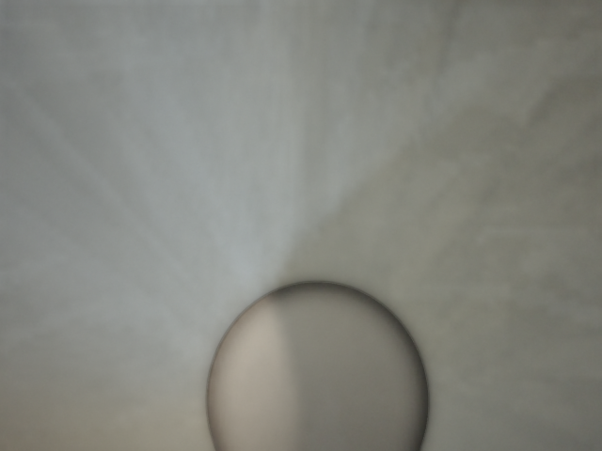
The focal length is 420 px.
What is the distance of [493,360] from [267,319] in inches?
2.50

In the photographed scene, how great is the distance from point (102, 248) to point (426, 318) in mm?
77

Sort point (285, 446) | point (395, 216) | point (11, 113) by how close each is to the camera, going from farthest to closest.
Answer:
point (285, 446)
point (395, 216)
point (11, 113)

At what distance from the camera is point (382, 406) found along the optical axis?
11.3 cm

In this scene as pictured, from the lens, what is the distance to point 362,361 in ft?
0.388

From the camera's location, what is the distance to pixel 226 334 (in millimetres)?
123

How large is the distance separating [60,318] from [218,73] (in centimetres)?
4.1

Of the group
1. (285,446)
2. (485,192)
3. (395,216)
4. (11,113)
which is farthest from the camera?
(285,446)

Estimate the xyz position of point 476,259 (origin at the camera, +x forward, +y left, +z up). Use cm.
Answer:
(7.8, -3.2, -0.6)

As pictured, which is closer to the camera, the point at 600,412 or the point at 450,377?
the point at 600,412

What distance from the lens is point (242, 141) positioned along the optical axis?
0.071 metres

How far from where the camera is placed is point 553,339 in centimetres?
6.4

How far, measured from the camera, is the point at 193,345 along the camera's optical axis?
0.104 meters

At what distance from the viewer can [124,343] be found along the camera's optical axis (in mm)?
75

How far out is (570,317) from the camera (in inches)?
2.37

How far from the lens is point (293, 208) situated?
92 mm

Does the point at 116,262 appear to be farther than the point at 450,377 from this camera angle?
No

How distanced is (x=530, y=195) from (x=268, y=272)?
0.070m

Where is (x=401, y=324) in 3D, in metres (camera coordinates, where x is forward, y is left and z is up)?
(0.123, -0.029, -0.029)

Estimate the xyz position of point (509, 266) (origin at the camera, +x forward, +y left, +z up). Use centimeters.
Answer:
(7.1, -3.5, -0.7)

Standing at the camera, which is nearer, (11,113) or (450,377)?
(11,113)

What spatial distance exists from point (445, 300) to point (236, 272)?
50mm

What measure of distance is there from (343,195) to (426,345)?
51 mm
